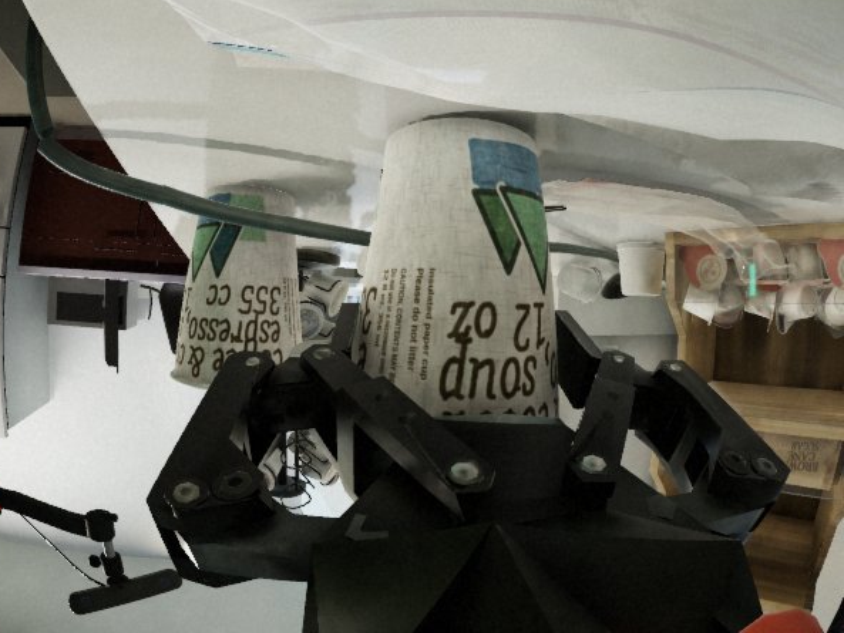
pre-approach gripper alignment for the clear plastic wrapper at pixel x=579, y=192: 2.5in to the right; 1.9in up
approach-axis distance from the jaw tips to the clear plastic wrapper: 1.4in
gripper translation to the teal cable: 5.6in to the left; 2.3in up; 0.3in forward
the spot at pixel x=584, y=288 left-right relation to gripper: right
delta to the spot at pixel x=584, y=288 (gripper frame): 8.7in to the right; 4.1in down; 12.5in forward
